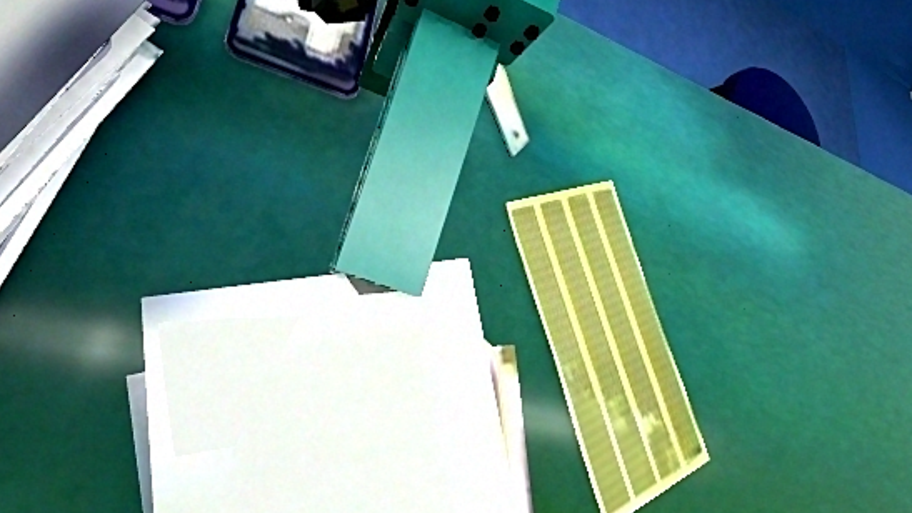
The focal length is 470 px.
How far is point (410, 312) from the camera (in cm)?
13.1
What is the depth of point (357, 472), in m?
0.119
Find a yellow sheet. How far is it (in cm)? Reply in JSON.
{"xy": [649, 438], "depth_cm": 30.2}
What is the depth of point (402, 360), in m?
0.128
